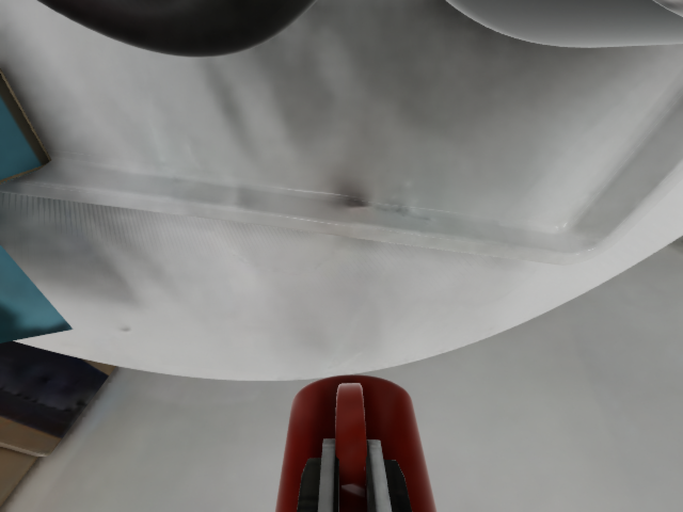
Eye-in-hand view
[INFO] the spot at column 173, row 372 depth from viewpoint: 36.0 cm
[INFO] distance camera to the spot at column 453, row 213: 19.3 cm
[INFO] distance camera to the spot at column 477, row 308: 27.0 cm
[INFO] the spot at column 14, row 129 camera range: 14.5 cm
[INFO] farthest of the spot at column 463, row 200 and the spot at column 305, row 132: the spot at column 463, row 200
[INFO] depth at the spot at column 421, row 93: 14.5 cm
